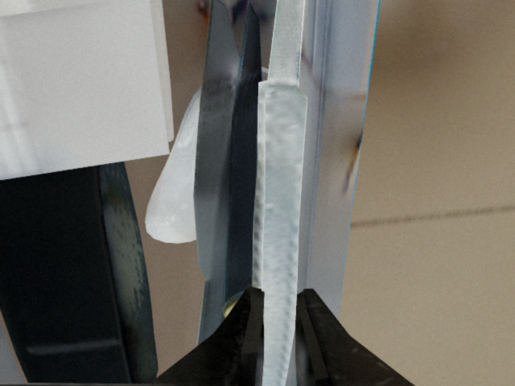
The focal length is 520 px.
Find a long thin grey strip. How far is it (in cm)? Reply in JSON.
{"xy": [284, 112], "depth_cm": 10.9}
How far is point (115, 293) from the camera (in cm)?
16.3
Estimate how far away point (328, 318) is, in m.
0.11
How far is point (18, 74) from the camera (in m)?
0.10
